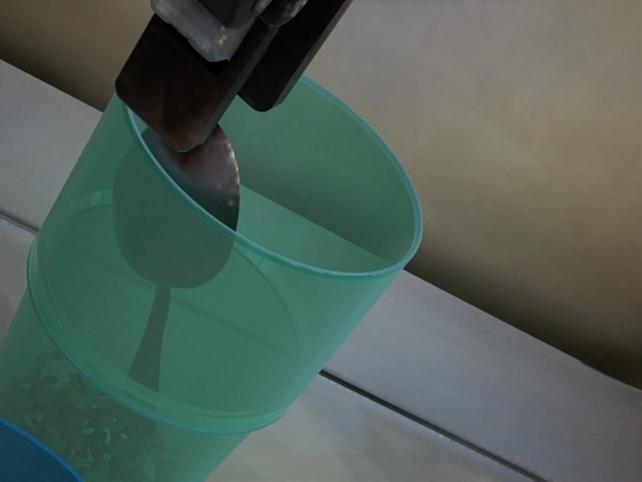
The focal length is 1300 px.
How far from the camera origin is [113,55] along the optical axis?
1.973 feet

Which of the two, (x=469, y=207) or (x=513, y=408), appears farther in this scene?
(x=469, y=207)

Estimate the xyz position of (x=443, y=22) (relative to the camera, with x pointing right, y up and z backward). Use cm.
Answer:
(5.4, 9.6, -57.5)

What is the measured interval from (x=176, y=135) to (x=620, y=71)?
0.36 metres

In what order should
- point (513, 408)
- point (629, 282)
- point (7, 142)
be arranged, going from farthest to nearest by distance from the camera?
point (629, 282) > point (513, 408) > point (7, 142)

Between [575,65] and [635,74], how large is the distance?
0.089 feet

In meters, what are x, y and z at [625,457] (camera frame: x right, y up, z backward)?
(0.134, -0.095, -0.572)

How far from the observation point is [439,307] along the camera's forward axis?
585 millimetres

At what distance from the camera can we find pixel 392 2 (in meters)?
0.57

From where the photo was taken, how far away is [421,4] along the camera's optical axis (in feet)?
1.87

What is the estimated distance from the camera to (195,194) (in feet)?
0.97

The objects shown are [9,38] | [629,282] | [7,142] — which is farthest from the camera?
[629,282]

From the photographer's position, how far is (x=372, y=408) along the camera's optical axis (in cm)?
51.1

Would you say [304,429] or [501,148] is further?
[501,148]

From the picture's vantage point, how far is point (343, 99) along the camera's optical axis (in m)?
0.60

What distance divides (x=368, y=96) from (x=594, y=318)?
172 millimetres

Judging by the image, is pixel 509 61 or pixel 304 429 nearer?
pixel 304 429

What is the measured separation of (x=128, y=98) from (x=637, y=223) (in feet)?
1.34

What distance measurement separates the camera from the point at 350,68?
593 millimetres

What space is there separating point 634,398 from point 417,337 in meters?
0.12

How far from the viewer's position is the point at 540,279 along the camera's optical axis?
655mm

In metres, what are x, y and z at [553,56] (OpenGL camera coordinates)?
(0.104, 0.082, -0.580)
